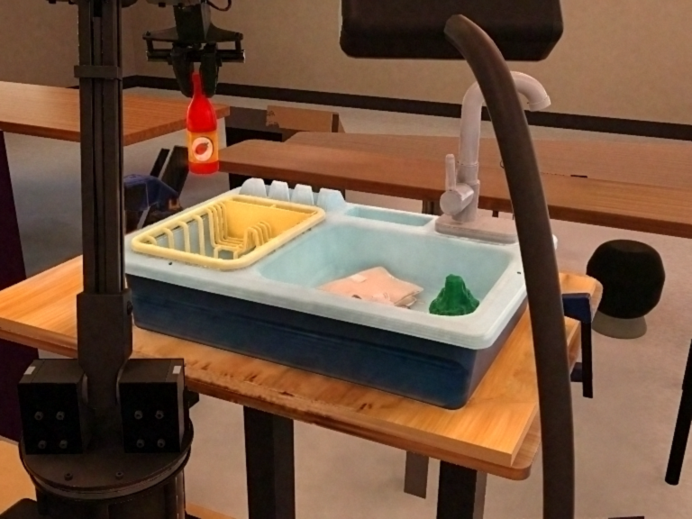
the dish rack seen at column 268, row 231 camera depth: 82.7cm
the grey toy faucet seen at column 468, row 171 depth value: 76.4cm
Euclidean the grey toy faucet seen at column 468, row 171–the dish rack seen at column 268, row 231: 22.7cm
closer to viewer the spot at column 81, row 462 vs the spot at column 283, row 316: the spot at column 81, row 462
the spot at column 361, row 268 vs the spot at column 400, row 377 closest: the spot at column 400, row 377
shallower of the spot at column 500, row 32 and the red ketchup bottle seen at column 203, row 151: the spot at column 500, row 32
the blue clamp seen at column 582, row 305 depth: 72.7cm
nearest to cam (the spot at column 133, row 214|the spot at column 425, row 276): the spot at column 425, row 276
